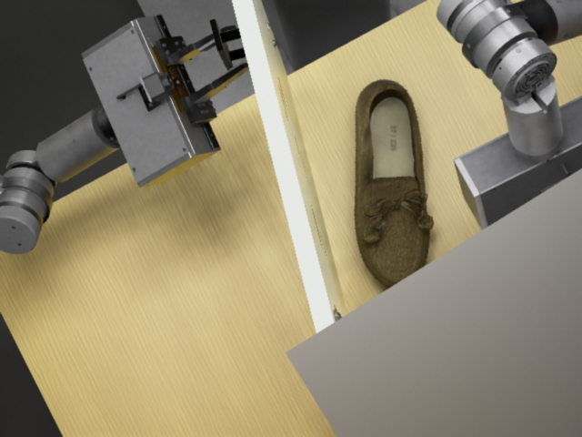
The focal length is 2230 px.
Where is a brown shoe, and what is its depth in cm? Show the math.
Position in the image: (387, 133)
Edges: (354, 187), (423, 177)
Apparent size = sqrt((423 - 354)^2 + (187 - 177)^2) = 70 px
Actual size ≈ 8.1 cm
Distance = focal length * actual size / apparent size = 2230 * 8.1 / 70 = 258.0 cm
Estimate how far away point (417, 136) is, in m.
2.578
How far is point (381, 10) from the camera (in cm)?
311.6
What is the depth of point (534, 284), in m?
1.691
